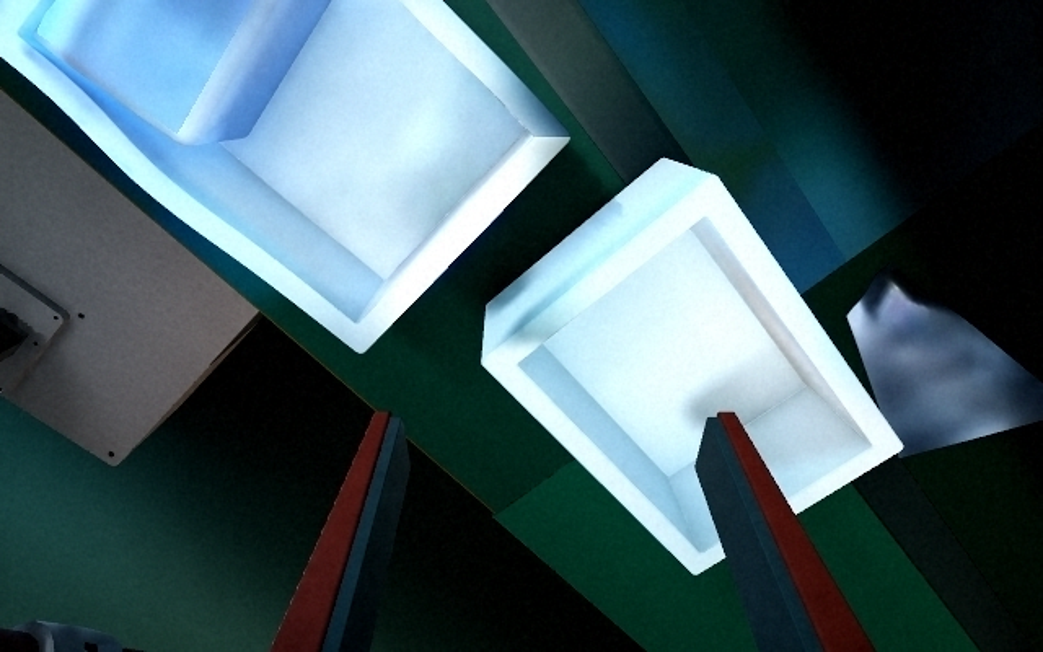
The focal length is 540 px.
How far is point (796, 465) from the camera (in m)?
0.43
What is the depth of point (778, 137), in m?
0.42
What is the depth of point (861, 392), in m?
0.38
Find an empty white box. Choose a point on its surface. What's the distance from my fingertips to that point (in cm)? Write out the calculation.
Where the fingertips would meet: at (551, 407), depth ≈ 15.6 cm
Empty white box: at (598, 359), depth ≈ 47.0 cm
Ahead = object depth − fingertip depth = 47.0 − 15.6 = 31.4 cm
Right of the fingertips ≈ 5.9 cm
Down from the fingertips ≈ 0.5 cm
Distance = √(ahead² + right² + down²) = √(31.4² + 5.9² + 0.5²) = 32.0 cm
